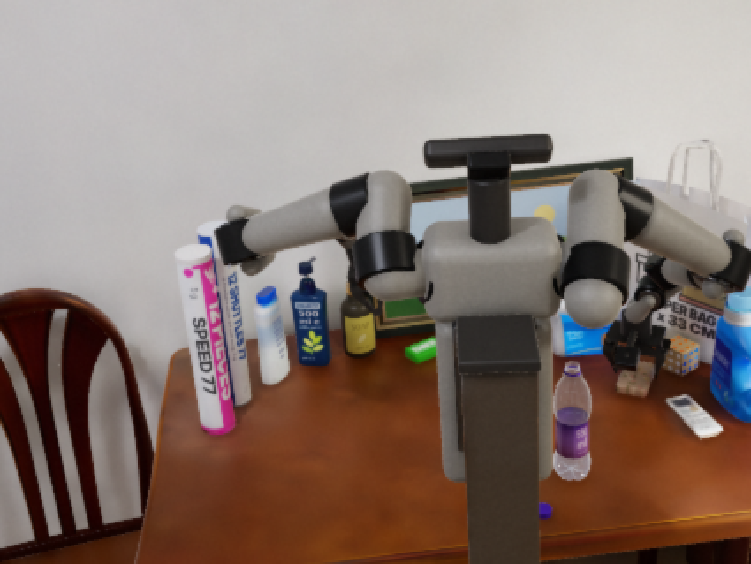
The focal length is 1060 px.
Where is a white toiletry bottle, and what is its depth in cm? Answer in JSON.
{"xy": [271, 365], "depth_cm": 219.8}
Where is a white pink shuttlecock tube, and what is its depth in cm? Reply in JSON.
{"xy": [219, 402], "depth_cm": 203.8}
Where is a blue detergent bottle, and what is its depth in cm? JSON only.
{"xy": [746, 365], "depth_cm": 195.2}
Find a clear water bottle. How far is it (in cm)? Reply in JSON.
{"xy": [576, 419], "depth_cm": 178.8}
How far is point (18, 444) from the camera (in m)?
2.257
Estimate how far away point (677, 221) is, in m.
1.586
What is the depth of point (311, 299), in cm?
219.8
